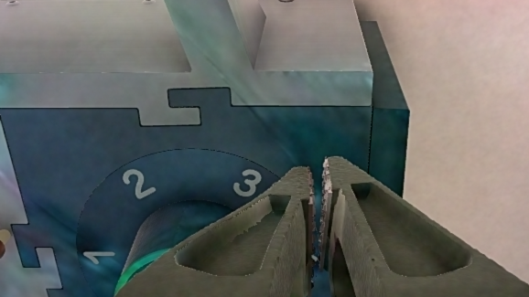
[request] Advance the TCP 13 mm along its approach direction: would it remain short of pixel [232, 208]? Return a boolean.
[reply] true
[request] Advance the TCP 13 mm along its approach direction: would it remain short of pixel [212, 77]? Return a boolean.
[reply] true
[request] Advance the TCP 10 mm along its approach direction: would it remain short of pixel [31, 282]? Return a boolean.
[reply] true
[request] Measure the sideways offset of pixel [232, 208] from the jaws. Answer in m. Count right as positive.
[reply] -0.02
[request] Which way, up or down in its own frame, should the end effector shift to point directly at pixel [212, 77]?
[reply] up
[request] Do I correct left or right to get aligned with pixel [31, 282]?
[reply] left
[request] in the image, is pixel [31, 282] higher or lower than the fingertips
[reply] lower
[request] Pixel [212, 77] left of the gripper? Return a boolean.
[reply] true
